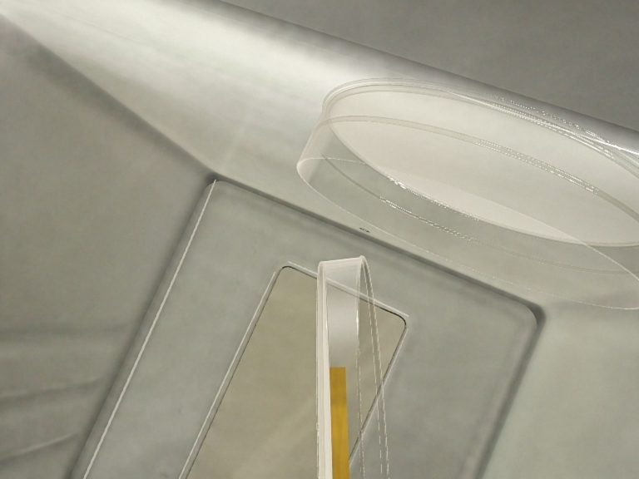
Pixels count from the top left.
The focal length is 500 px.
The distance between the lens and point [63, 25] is 16.5 centimetres.
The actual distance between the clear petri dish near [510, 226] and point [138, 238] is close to 25.5 centimetres.
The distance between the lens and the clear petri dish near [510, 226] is 16.3 centimetres.
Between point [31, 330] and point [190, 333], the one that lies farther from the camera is point [190, 333].
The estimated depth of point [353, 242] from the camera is 36.2 centimetres.
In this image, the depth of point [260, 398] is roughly 35.8 centimetres.
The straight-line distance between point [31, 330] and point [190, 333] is 11.5 centimetres.
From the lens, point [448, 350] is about 34.0 centimetres away.
